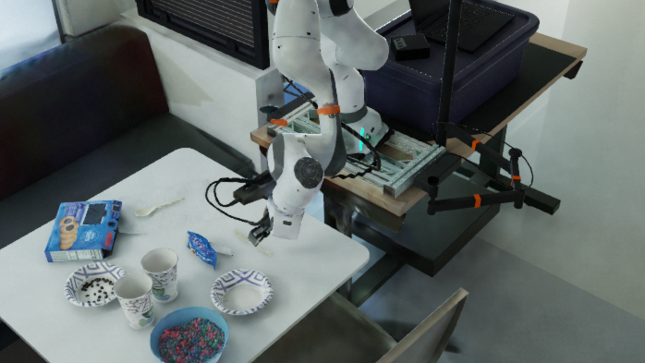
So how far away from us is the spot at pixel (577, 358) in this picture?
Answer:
2.62 m
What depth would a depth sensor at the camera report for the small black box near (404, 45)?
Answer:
2.37 m
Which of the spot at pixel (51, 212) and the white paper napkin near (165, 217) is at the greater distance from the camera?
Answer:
The spot at pixel (51, 212)
